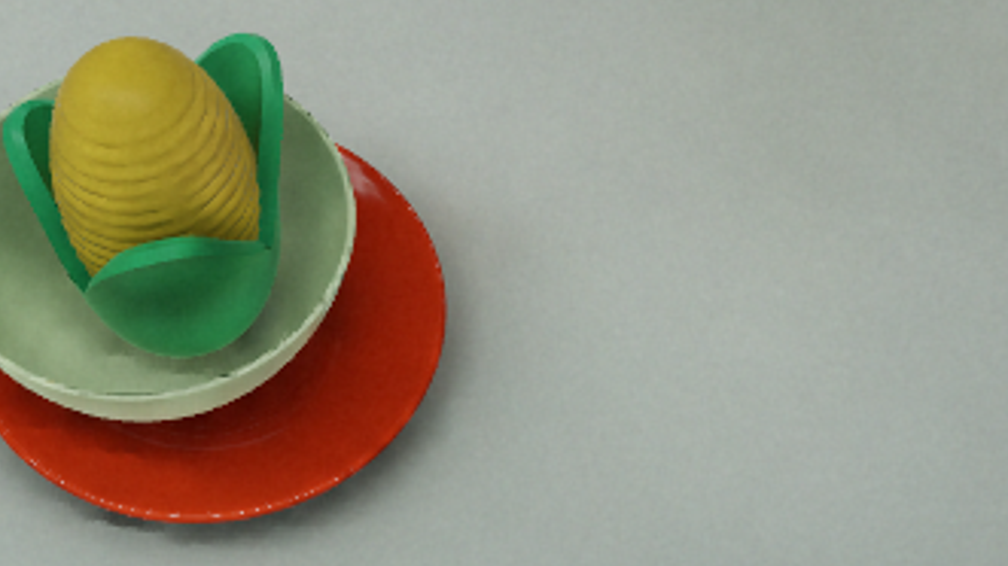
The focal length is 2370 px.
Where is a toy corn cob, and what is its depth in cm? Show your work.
Pixel: (187, 235)
Edge pixels: (27, 196), (280, 196)
Span in the image = 280 - 27 = 253 px
Physical span: about 4.8 cm
Depth = focal length * physical span / span in the image = 2370 * 4.8 / 253 = 45.0 cm
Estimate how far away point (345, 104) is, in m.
0.53
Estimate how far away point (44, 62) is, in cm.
54.1
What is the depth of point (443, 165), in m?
0.52
